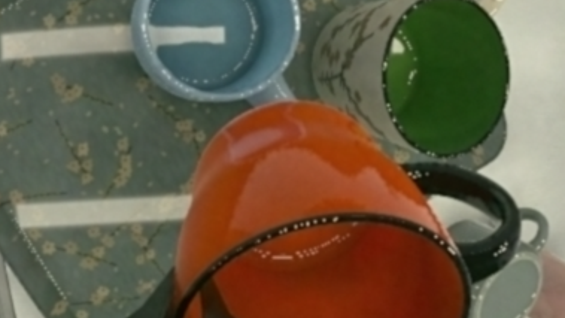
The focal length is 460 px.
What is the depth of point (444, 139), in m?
0.283
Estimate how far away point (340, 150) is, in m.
0.125
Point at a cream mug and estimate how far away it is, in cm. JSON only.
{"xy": [422, 93], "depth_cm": 34.4}
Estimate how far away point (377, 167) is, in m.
0.119
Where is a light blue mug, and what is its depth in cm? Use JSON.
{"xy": [243, 26], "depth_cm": 32.2}
